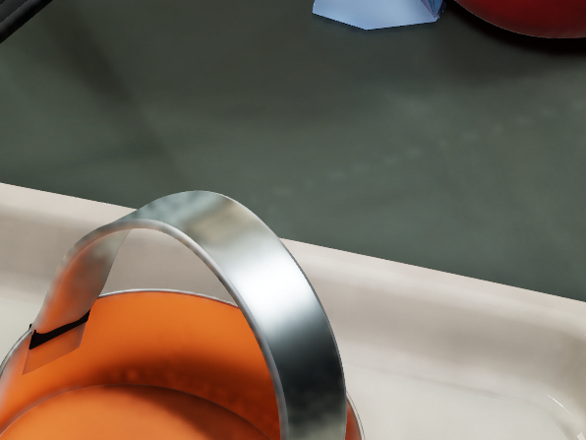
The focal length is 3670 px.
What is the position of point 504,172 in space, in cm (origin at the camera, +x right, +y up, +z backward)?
(3.7, 0.8, -63.7)

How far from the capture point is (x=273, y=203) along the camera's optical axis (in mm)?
619

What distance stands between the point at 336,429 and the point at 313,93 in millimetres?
143

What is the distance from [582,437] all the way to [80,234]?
88mm

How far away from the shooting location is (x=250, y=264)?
0.50 meters

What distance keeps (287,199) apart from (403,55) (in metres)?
0.04

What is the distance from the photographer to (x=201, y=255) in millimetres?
499

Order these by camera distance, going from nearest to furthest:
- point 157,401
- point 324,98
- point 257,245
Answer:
1. point 257,245
2. point 157,401
3. point 324,98

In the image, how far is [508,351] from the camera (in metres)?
0.60

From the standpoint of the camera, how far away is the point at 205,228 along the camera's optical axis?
50.3 cm

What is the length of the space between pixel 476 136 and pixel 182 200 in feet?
0.45

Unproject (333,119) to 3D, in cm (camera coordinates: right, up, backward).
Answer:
(0.7, 1.7, -63.6)

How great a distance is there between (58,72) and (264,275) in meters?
0.14

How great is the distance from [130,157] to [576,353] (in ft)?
0.27

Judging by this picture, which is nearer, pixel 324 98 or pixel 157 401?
pixel 157 401

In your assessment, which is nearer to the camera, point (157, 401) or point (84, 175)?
point (157, 401)

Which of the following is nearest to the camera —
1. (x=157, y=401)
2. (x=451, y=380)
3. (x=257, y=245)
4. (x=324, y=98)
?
(x=257, y=245)

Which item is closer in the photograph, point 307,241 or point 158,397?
point 158,397

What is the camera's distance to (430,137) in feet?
2.10

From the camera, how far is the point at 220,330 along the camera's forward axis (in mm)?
553

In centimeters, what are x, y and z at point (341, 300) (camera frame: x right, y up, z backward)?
(0.8, -1.3, -59.4)

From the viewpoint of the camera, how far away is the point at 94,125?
2.042ft

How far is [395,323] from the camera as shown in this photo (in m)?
0.60
